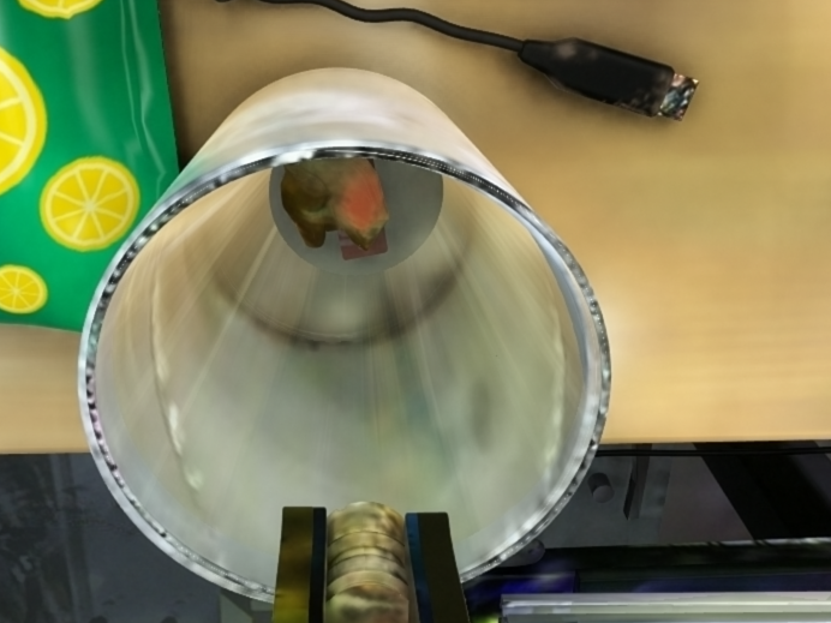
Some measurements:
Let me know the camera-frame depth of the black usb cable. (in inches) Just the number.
10.2
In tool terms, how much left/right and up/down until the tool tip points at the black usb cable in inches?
2.9 to the right / 1.8 up
